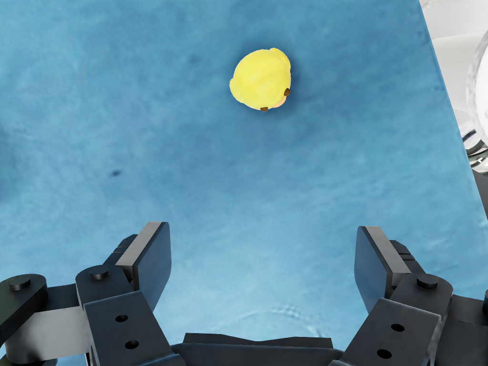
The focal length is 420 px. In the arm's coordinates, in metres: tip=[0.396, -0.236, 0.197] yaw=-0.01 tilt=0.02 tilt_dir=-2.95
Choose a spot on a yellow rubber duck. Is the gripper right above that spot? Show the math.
Yellow rubber duck: at (252, 74)
Going straight down, the gripper lands at: (269, 167)
Error right in the picture ~ -0.009 m
Error up in the picture ~ 0.059 m
Picture right, in the arm's axes = (cos(yaw), sin(yaw)) = (cos(-0.01), sin(-0.01)) = (1.000, -0.010)
Picture up, in the arm's axes = (-sin(yaw), cos(yaw)) = (0.010, 1.000)
Move = error right * picture right + error up * picture up = -0.009 * (1.000, -0.010) + 0.059 * (0.010, 1.000) = (-0.008, 0.059) m
Target = tip + move = (0.396, -0.236) + (-0.008, 0.059) = (0.388, -0.177) m
Length of the move = sqrt((-0.008)**2 + 0.059**2) = 0.060 m
Lined up (within 0.02 m)? 0.060 >= 0.02, so no
